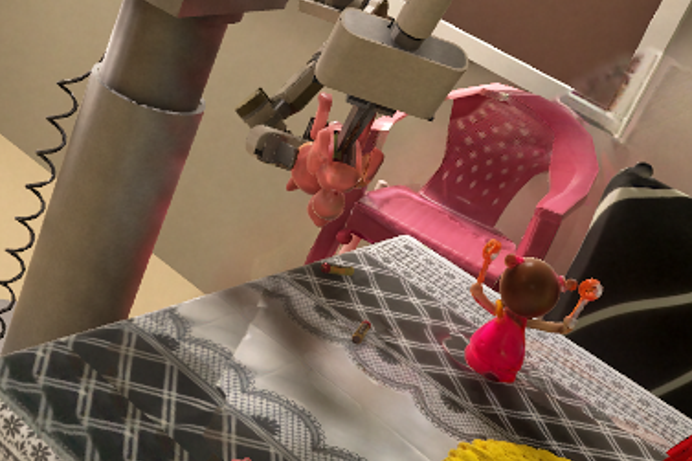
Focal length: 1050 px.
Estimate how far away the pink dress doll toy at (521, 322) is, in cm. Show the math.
Actual size ≈ 17.0 cm
Edges: (498, 381), (545, 262)
Apparent size = √((545 - 498)² + (381 - 262)²) = 128 px
Distance = focal length · actual size / apparent size = 1050 · 17.0 / 128 = 139.5 cm
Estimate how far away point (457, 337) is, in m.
1.45
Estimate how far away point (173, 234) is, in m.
2.92
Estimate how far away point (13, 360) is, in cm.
105.1
